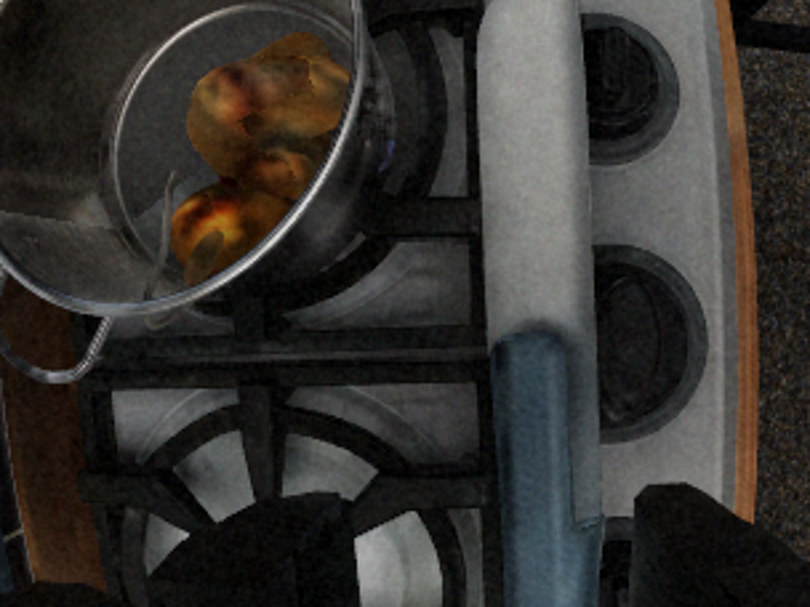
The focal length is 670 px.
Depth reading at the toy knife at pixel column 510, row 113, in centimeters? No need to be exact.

About 17 cm from the camera.

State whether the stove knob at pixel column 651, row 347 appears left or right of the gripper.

Looks like right.

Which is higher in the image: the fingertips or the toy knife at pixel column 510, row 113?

In the image, the toy knife at pixel column 510, row 113 appears higher than the fingertips.

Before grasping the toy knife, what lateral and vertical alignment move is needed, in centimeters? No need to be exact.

Shift it 1 cm right and 10 cm up.

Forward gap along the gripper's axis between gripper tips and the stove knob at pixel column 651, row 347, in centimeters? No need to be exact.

6 cm in the pointing direction.

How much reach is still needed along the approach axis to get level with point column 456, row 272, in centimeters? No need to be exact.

It's 8 cm.

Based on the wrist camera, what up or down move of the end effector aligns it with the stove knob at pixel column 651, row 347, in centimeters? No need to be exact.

I'd say 3 cm up.

